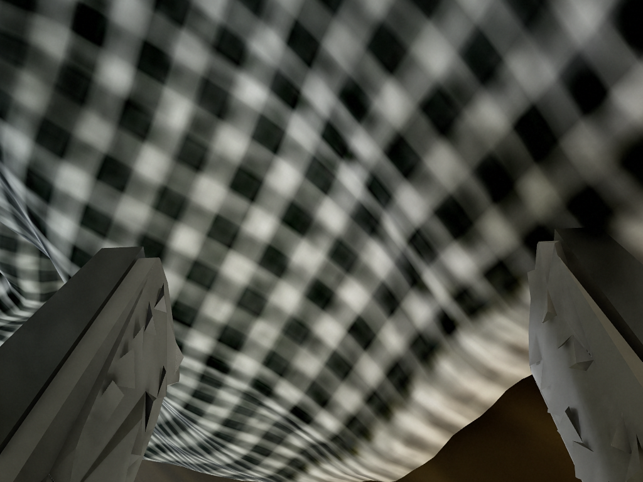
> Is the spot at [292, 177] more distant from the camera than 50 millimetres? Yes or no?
yes
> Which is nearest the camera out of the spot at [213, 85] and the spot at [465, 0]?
the spot at [465, 0]
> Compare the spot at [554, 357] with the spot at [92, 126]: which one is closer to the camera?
the spot at [554, 357]
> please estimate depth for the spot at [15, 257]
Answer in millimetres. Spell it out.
one hundred sixty-nine millimetres
